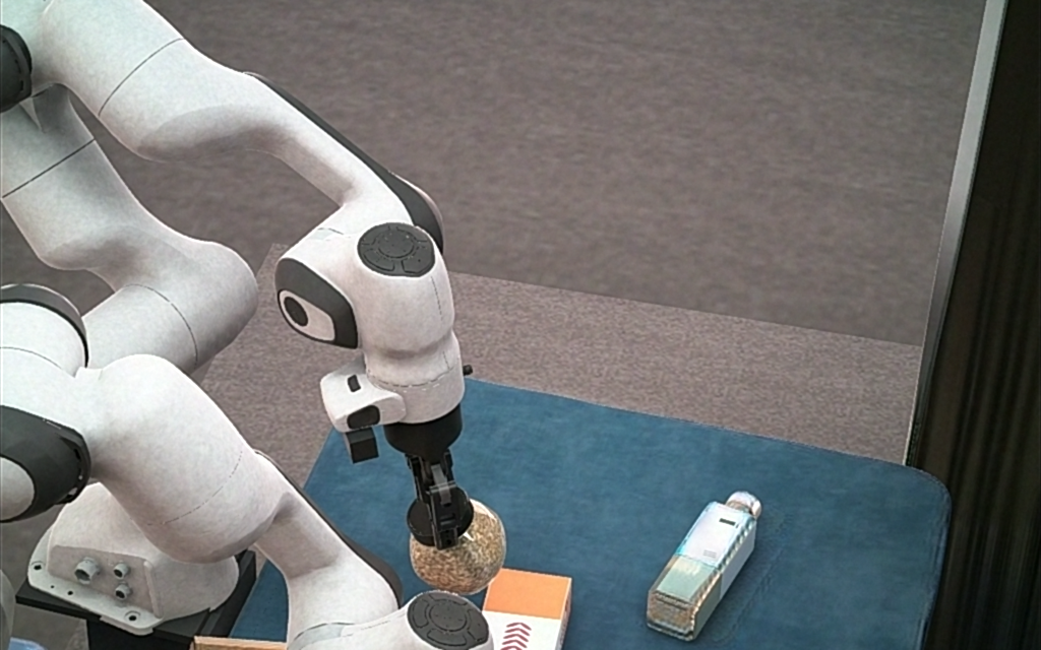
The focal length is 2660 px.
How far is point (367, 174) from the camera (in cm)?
250.1
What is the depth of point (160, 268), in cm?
263.3
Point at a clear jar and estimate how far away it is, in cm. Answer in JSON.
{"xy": [482, 550], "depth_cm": 258.3}
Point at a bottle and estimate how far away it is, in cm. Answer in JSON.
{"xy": [685, 614], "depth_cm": 279.4}
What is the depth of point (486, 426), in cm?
308.4
